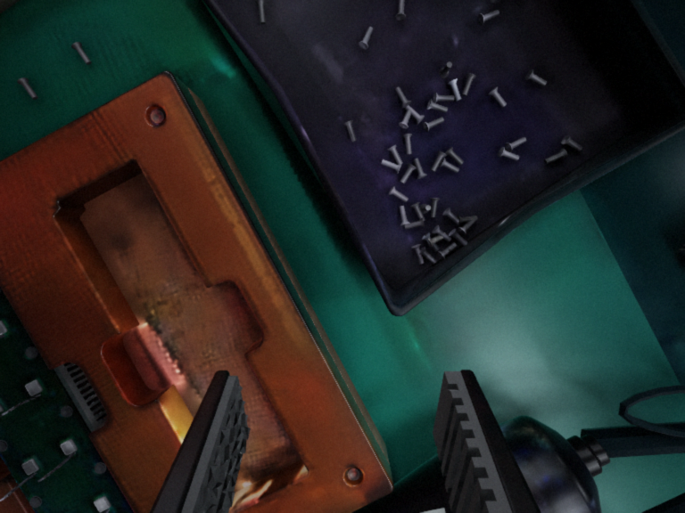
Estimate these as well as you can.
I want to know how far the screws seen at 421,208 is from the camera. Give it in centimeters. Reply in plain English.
The camera is 20.0 cm from the screws seen at 421,208.

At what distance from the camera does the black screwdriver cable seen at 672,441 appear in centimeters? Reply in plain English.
Roughly 17.6 cm from the viewpoint.

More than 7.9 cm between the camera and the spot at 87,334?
Yes.

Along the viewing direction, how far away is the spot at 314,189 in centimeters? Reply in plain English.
20.4 cm or so.

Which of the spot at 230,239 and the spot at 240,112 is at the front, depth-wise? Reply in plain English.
That would be the spot at 230,239.

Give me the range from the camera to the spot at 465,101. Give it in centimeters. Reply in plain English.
Maybe 19.8 cm.

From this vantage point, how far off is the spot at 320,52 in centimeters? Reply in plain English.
It's about 19.6 cm away.

